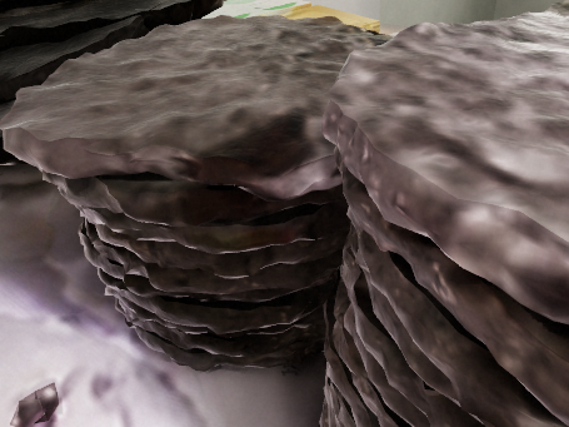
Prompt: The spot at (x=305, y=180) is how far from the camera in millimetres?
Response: 144

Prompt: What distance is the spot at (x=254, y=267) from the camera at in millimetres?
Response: 174

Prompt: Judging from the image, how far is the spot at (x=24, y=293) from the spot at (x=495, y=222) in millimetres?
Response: 317

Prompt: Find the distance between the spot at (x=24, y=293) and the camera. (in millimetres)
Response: 309

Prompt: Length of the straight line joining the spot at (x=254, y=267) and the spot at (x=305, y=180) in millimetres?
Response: 48

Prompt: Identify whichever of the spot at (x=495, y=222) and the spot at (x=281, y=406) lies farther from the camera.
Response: spot at (x=281, y=406)

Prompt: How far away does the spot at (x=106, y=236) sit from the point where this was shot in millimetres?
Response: 194

